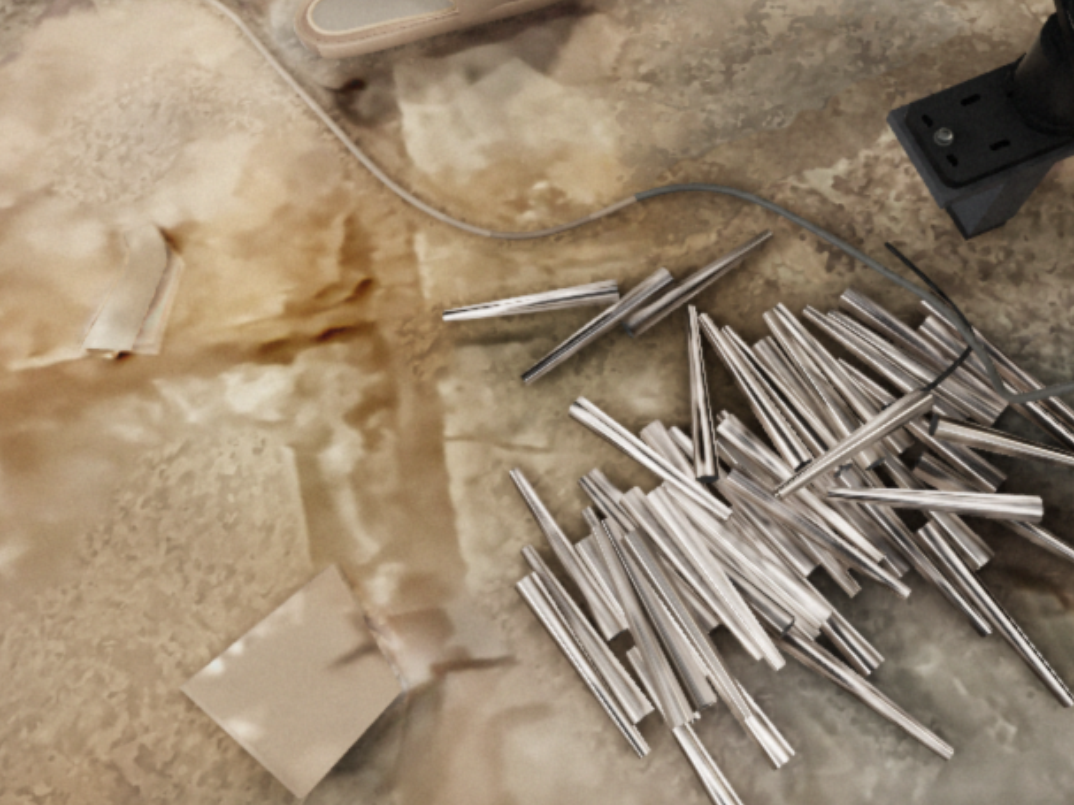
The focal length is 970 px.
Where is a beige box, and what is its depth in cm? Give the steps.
Pixel: (333, 683)
Endpoints: (255, 624), (352, 744)
Apparent span = sqrt((352 - 255)**2 + (744 - 624)**2) = 154 px
Actual span ~ 12.7 cm
Distance = focal length * actual span / apparent span = 970 * 12.7 / 154 = 80.0 cm
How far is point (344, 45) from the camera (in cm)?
96.5
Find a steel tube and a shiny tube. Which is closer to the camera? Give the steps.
Steel tube: at (667, 299), depth ~ 83.9 cm
Shiny tube: at (650, 657), depth ~ 72.0 cm
Compare the depths: 72.0 < 83.9
Closer to the camera: shiny tube
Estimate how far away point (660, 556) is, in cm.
76.5
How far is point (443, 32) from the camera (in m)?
0.979
